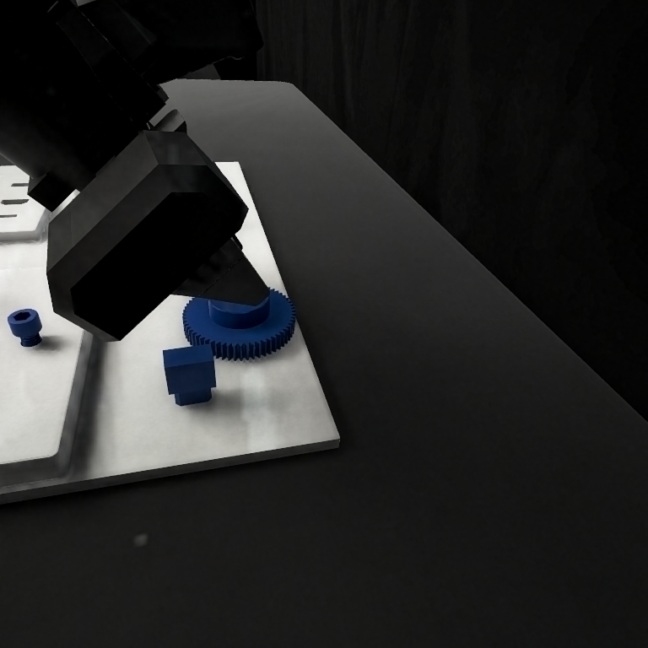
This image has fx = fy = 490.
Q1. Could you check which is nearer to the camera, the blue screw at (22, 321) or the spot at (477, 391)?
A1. The blue screw at (22, 321) is in front.

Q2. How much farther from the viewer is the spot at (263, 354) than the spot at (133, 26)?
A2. Roughly 96 mm.

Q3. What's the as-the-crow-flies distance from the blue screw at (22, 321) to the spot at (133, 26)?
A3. Approximately 138 mm.

